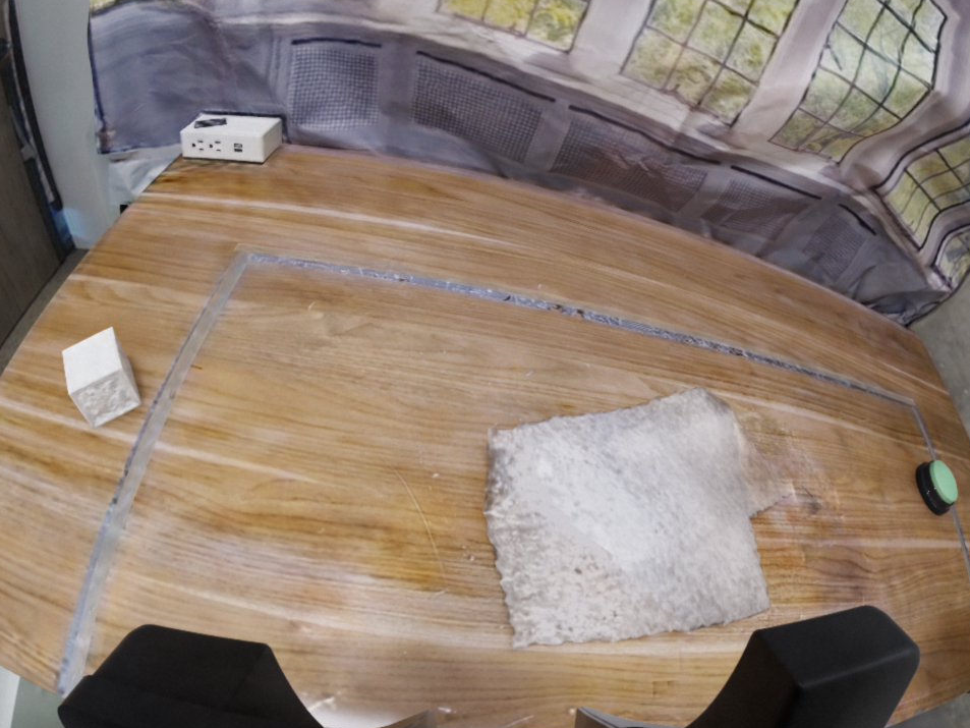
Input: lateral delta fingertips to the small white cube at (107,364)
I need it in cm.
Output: Left by 31.3 cm
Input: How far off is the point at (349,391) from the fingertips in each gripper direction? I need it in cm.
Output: Left by 12.7 cm, up by 3.8 cm and forward by 30.3 cm
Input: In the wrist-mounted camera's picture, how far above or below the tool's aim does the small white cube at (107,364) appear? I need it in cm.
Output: Up by 8.5 cm
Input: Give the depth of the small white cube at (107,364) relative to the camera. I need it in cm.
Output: Roughly 31.2 cm
